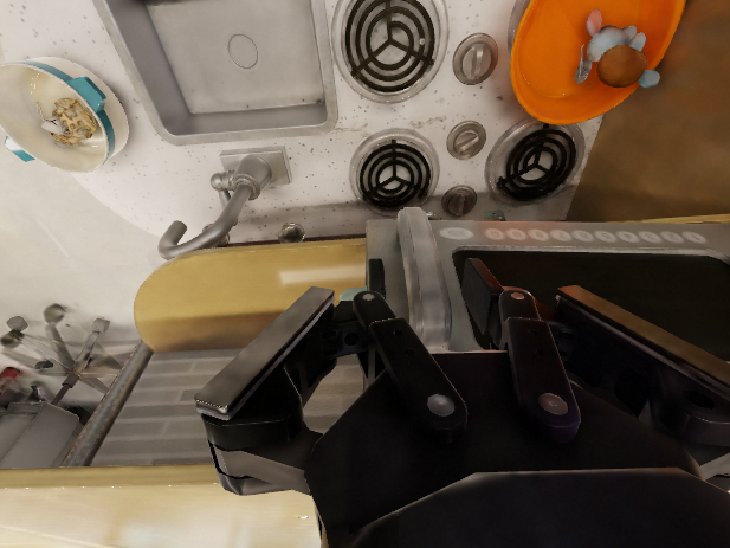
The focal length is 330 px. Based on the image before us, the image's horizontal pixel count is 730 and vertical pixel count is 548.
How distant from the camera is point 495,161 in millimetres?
470

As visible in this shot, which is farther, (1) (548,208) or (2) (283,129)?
(1) (548,208)

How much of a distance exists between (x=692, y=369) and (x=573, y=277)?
14.7 cm

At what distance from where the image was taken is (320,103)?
19.27 inches

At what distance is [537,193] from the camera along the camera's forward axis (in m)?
0.497

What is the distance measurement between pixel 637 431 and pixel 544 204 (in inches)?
20.71

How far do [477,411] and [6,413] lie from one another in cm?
188.3

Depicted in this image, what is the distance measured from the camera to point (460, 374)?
90mm

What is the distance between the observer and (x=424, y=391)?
0.252 ft

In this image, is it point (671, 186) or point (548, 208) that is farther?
point (548, 208)

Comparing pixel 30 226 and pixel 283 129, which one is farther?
pixel 30 226

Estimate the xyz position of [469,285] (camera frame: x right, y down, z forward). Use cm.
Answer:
(5.1, 0.6, 16.1)

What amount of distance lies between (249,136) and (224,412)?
1.512 feet

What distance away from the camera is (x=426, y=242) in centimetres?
18.5

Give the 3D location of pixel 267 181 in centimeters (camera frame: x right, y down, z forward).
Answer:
(-13.6, -13.0, 46.3)

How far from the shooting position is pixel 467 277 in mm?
163

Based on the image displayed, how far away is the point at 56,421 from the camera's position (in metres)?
1.349
